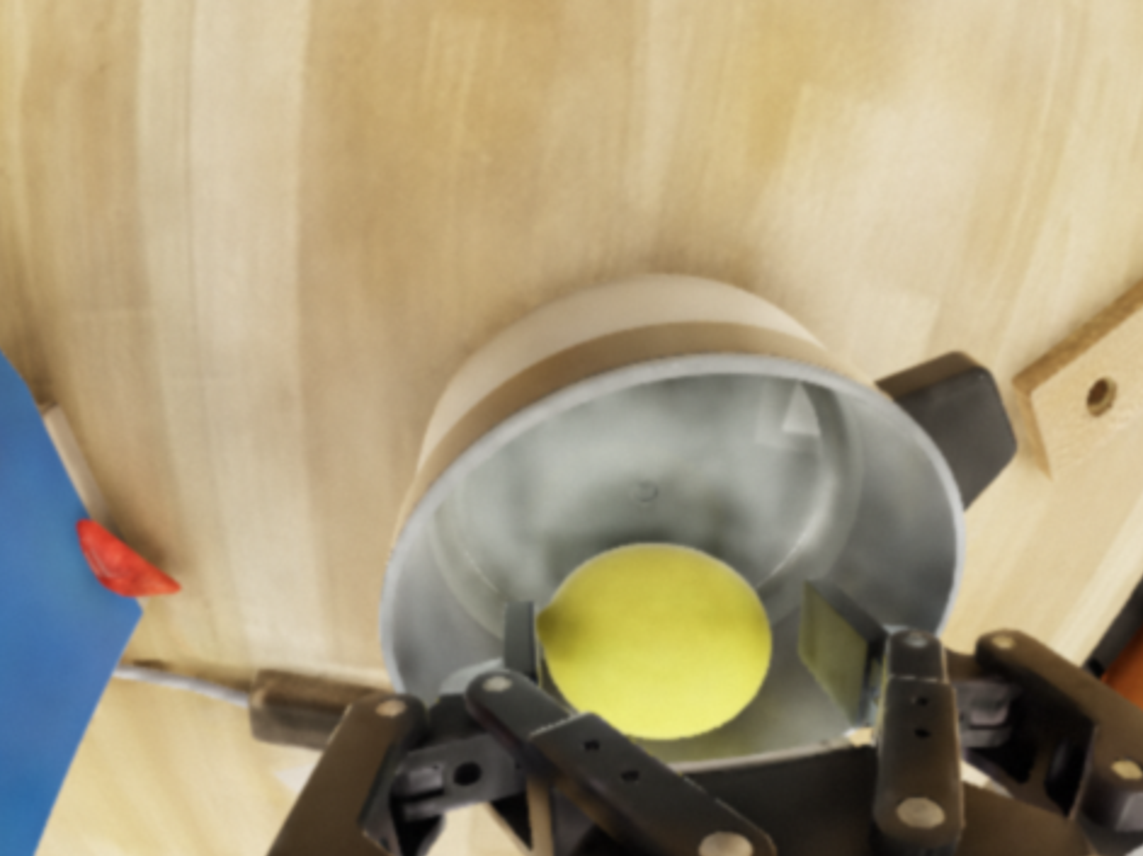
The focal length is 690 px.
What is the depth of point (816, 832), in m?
0.078
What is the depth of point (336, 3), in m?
0.110
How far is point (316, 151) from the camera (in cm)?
12.9
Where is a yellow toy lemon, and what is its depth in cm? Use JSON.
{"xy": [692, 660], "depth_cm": 15.4}
